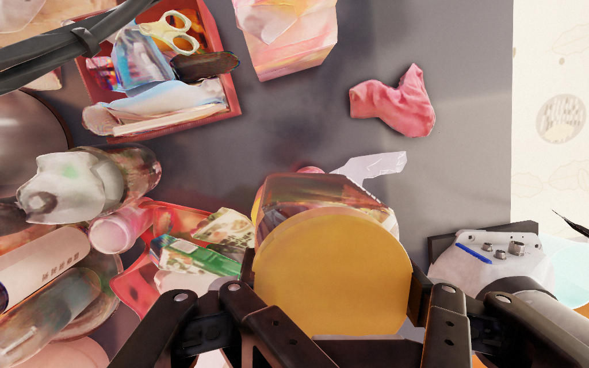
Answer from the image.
the sauce bottle at 22,267 lateral displacement from the fingertips: 35.5 cm left.
the glass bottle at 41,324 lateral displacement from the fingertips: 35.1 cm left.
the pink cloth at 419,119 lateral displacement from the fingertips: 20.2 cm right.
tool-frame up/down offset to the glass bottle at 41,324: 19.1 cm down.
